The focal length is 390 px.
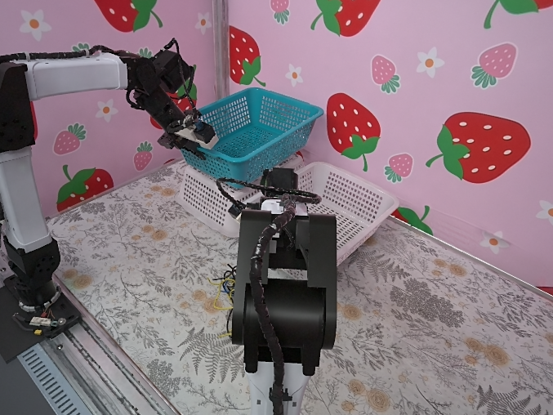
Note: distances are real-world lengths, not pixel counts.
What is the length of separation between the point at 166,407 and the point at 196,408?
4.9cm

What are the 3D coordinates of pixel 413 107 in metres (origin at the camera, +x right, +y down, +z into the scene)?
(0.330, -0.240, 0.942)

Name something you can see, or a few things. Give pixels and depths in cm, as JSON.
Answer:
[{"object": "white plastic basket", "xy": [387, 201], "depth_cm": 97.2}, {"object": "teal plastic basket", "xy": [251, 95], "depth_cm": 114.8}]

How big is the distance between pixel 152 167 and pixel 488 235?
3.238ft

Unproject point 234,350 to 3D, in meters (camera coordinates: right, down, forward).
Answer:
(-0.078, 0.267, 0.739)

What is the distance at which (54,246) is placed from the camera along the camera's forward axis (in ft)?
2.386

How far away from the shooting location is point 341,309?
826 millimetres

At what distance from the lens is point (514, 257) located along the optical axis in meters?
0.931

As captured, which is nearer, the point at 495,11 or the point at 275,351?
the point at 275,351

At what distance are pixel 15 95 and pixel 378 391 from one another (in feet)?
2.448

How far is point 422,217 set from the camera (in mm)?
1050

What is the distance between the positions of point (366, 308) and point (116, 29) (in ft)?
2.954

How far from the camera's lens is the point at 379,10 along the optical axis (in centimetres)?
89.6

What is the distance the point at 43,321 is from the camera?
0.734 meters

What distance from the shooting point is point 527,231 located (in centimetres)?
88.6

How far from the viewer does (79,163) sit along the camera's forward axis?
3.504 feet

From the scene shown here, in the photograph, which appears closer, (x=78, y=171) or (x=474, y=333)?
(x=474, y=333)

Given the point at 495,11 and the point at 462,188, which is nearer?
the point at 495,11
